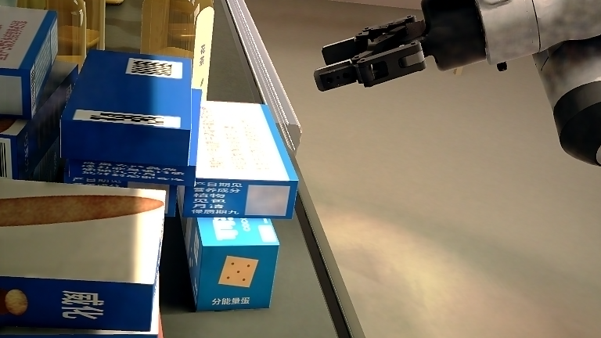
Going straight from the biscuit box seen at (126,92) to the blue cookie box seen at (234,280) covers 5.5 in.
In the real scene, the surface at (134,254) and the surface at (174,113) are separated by 5.2 in, point to point.
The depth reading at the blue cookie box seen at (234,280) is 17.4 in.
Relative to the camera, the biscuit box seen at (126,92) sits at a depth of 17.3 in.
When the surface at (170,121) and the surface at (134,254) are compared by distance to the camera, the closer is the surface at (134,254).
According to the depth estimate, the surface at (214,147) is 18.8 in from the camera.
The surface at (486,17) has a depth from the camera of 24.5 in.
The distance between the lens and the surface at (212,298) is 17.5 in.
